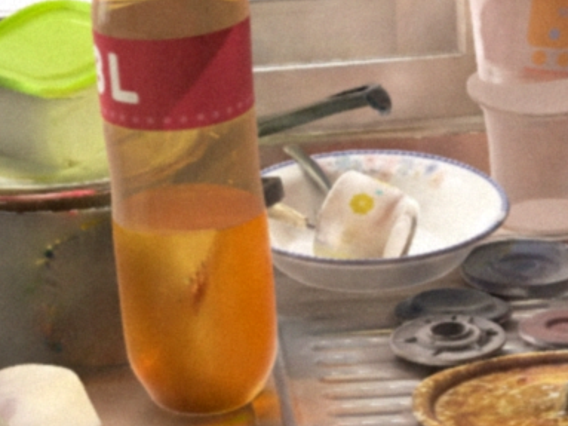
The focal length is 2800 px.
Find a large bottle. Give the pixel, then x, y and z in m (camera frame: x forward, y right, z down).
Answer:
(183,77), at (1.810, -0.065, -0.087)

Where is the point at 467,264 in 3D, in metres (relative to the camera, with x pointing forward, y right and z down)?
(2.175, 0.143, 0.040)

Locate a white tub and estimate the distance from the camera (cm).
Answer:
(552,46), 217.5 cm

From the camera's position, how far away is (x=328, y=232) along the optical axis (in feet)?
6.951

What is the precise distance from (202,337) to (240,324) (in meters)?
0.028

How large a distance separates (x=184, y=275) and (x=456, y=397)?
216 mm

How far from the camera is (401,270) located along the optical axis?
2101mm

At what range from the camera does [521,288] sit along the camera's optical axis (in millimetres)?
2126

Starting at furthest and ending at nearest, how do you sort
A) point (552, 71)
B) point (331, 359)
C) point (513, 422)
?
point (552, 71), point (331, 359), point (513, 422)

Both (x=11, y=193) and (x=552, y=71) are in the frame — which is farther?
(x=552, y=71)

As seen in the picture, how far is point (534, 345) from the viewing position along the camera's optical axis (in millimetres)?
2042

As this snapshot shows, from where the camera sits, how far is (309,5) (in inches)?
92.69

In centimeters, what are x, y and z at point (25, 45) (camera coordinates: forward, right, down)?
(209.7, -19.3, -12.5)

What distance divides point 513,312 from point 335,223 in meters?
0.150

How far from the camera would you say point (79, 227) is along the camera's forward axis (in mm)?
1969

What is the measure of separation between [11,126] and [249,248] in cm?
27.7

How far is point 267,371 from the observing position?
1909 millimetres

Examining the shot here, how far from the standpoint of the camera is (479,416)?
6.176 ft

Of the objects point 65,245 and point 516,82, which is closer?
point 65,245
